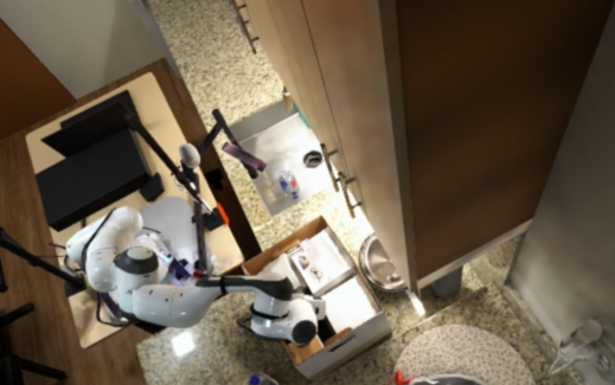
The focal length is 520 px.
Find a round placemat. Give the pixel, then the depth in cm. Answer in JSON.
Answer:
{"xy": [501, 363], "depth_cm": 155.8}

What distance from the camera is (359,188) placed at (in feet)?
3.921

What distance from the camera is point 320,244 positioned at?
5.739 ft

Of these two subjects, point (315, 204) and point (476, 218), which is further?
point (315, 204)

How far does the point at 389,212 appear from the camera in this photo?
0.979 meters

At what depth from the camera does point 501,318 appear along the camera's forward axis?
1625 millimetres

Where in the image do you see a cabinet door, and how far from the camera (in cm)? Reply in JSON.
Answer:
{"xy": [341, 17], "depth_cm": 62.5}

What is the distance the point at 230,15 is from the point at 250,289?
182.0cm

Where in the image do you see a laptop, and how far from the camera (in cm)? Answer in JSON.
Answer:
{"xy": [94, 128], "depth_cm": 231.3}

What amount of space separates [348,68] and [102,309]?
1706 millimetres

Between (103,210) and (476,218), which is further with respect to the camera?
(103,210)

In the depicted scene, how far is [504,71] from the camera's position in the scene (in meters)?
0.670

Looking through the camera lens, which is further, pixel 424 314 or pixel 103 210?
pixel 103 210

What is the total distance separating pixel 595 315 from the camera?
44.97 inches

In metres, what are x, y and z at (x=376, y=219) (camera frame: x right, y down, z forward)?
(0.158, 0.062, 1.186)

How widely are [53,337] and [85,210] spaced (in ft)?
3.894

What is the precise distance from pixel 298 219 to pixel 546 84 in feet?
4.648

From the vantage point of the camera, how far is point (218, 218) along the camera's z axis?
2.137m

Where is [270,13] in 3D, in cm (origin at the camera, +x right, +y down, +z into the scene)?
(-8.1, -39.9, 116.2)

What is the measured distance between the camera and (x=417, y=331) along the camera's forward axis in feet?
5.451
